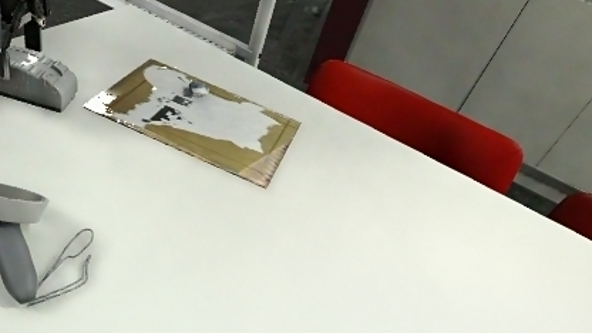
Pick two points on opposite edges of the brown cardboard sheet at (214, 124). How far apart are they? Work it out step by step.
Physical size ≈ 29.4 cm
Edges: (116, 81), (284, 156)
Apparent size = √((284 - 116)² + (156 - 81)²) = 184 px
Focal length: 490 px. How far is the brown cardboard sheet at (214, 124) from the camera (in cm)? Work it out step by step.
Depth = focal length × physical size / apparent size = 490 × 29.4 / 184 = 78.3 cm
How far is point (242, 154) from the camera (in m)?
0.731
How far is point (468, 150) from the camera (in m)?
1.015
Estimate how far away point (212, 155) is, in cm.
70.8
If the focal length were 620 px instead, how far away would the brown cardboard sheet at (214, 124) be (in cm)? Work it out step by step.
Depth = focal length × physical size / apparent size = 620 × 29.4 / 184 = 99.1 cm
